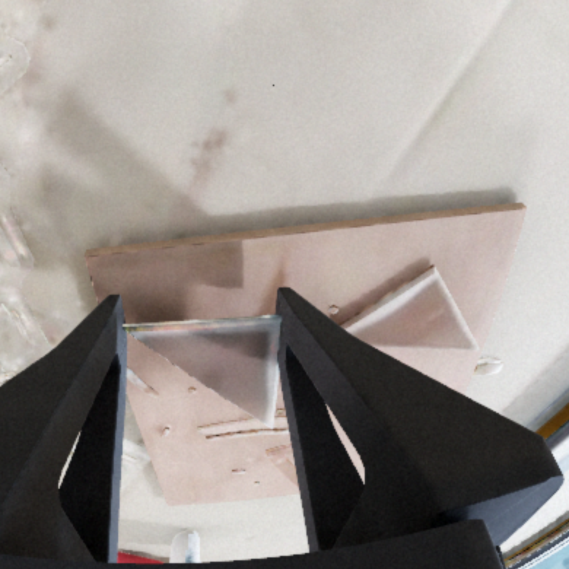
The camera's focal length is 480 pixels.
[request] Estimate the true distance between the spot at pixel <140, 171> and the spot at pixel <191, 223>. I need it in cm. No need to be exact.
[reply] My estimate is 2 centimeters.
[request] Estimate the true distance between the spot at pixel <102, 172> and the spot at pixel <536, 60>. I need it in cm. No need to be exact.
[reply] My estimate is 11 centimeters.
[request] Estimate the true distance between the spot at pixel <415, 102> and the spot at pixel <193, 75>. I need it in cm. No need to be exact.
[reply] My estimate is 5 centimeters.
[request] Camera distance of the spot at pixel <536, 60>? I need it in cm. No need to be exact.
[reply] Approximately 10 centimeters.
